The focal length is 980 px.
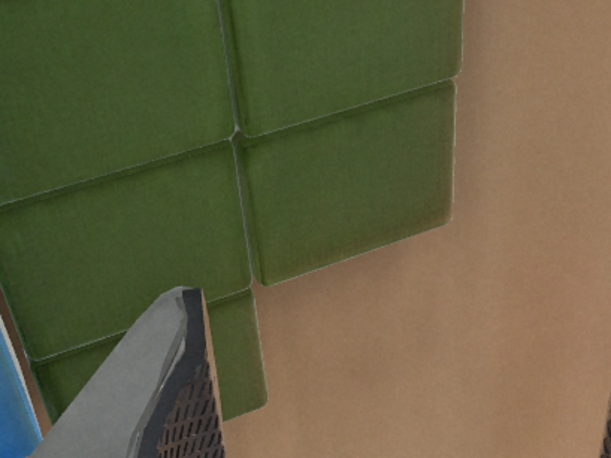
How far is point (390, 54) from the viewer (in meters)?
0.14

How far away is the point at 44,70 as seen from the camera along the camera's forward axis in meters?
0.12

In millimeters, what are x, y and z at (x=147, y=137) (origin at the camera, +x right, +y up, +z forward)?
(-21, 12, 133)

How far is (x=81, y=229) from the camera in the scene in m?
0.14

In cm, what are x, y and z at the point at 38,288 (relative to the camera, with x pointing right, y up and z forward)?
(-3.8, -0.8, 14.0)

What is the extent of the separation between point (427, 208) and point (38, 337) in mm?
65

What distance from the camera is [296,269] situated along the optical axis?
0.16 metres

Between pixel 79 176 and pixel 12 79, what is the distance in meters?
0.02

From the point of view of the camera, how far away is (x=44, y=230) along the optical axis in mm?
135

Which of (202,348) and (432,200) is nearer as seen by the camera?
(202,348)

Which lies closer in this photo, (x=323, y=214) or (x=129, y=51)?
(x=129, y=51)

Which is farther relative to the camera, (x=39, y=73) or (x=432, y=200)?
(x=432, y=200)

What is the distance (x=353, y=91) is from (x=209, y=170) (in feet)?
0.08

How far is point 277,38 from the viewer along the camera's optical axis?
0.436ft

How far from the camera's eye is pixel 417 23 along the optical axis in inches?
5.54

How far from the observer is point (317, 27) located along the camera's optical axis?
13.4 centimetres
